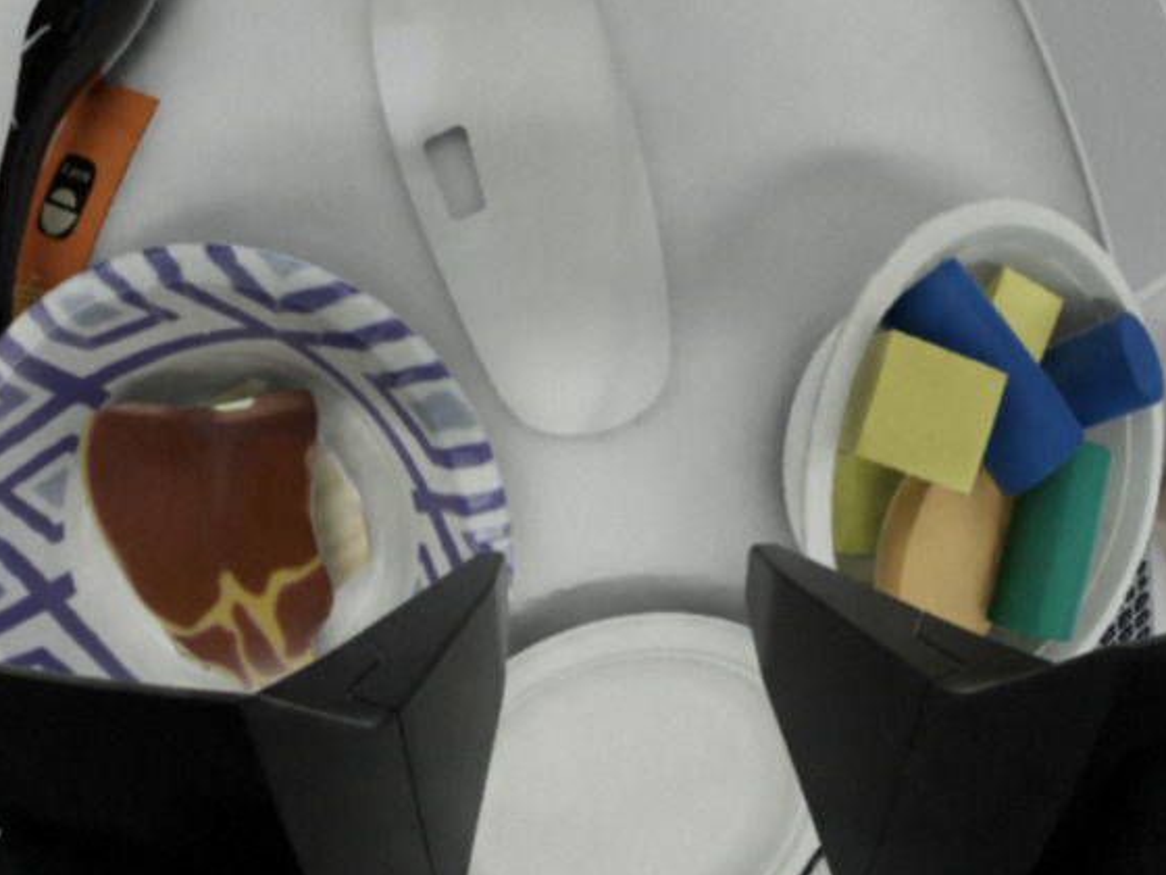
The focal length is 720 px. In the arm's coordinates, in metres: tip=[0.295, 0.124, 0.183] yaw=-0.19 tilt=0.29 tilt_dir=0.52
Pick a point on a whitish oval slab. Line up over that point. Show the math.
Whitish oval slab: at (559, 353)
Going straight down, the gripper lands at: (526, 479)
Error right in the image ≈ 0.009 m
Error up in the image ≈ 0.035 m
Image right, in the arm's axes = (cos(yaw), sin(yaw)) = (cos(-0.19), sin(-0.19)) = (0.982, -0.189)
Image up, in the arm's axes = (-sin(yaw), cos(yaw)) = (0.189, 0.982)
Move = error right * image right + error up * image up = 0.009 * (0.982, -0.189) + 0.035 * (0.189, 0.982) = (0.015, 0.033) m
Target = tip + move = (0.295, 0.124) + (0.015, 0.033) = (0.310, 0.157) m
Distance to move = sqrt(0.015^2 + 0.033^2) = 0.036 m
Lined up to begin with (within 0.02 m)? 0.036 >= 0.02, so no
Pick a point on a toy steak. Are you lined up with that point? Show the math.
Toy steak: at (238, 594)
Going straight down, the gripper lands at: (526, 479)
Error right in the image ≈ -0.079 m
Error up in the image ≈ -0.020 m
Image right, in the arm's axes = (cos(yaw), sin(yaw)) = (cos(-0.19), sin(-0.19)) = (0.982, -0.189)
Image up, in the arm's axes = (-sin(yaw), cos(yaw)) = (0.189, 0.982)
Move = error right * image right + error up * image up = -0.079 * (0.982, -0.189) + (-0.020) * (0.189, 0.982) = (-0.081, -0.005) m
Target = tip + move = (0.295, 0.124) + (-0.081, -0.005) = (0.214, 0.119) m
Distance to move = sqrt((-0.081)^2 + (-0.005)^2) = 0.081 m
Lined up (within 0.02 m)? 0.081 >= 0.02, so no
